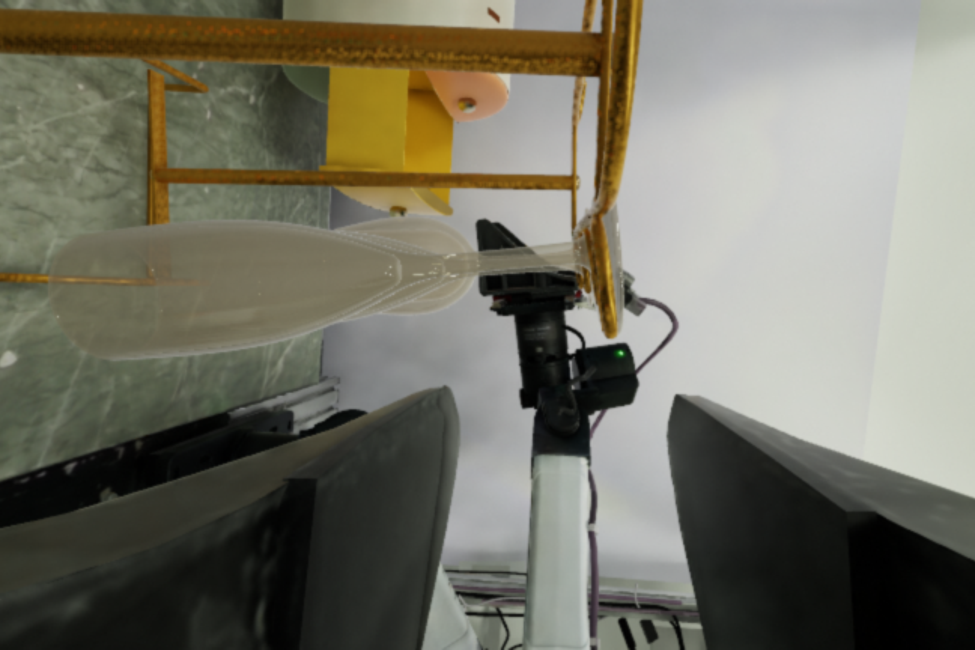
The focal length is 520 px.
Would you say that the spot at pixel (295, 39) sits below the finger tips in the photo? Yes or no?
No.

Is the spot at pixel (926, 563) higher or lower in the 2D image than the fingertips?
In the 2D image, the spot at pixel (926, 563) appears lower than the fingertips.

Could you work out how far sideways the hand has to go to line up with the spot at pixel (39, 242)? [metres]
0.327 m left to line up with the spot at pixel (39, 242).

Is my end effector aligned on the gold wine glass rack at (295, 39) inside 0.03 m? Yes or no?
no

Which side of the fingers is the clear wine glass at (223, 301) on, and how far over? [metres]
I'd say 0.126 m left.

